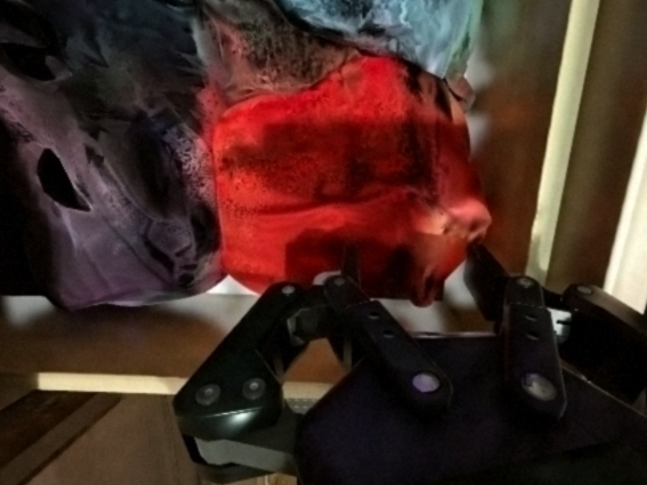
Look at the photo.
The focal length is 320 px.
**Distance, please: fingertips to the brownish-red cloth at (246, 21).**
6.8 inches

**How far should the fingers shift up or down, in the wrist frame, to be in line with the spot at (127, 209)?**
0.7 inches up

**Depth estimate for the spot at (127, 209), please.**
6.9 inches

